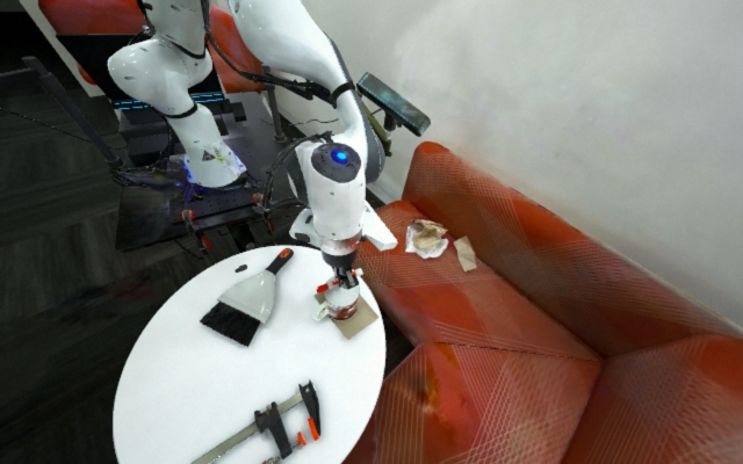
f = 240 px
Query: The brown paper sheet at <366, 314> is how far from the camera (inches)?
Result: 26.4
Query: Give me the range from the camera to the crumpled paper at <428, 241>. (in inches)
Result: 46.8
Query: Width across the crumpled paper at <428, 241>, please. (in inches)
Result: 8.2
